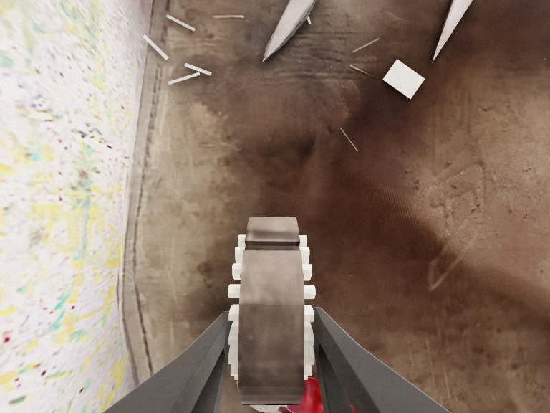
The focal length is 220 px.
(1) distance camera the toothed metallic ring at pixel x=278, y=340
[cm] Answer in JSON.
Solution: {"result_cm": 8.8}
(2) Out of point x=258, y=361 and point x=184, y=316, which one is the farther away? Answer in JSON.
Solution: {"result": "point x=184, y=316"}
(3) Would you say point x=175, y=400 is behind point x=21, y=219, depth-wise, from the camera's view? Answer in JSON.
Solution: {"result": false}
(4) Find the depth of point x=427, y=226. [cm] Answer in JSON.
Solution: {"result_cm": 19.2}
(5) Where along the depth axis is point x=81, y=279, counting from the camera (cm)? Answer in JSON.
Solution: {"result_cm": 14.9}
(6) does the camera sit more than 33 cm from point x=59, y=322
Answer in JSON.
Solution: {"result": false}
